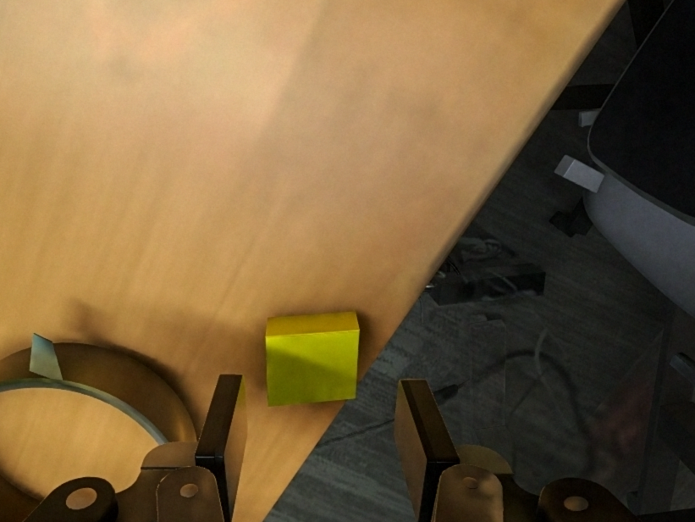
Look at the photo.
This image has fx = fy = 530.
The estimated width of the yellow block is 0.03m.
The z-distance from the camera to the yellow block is 0.16m.
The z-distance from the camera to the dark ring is 0.17m.
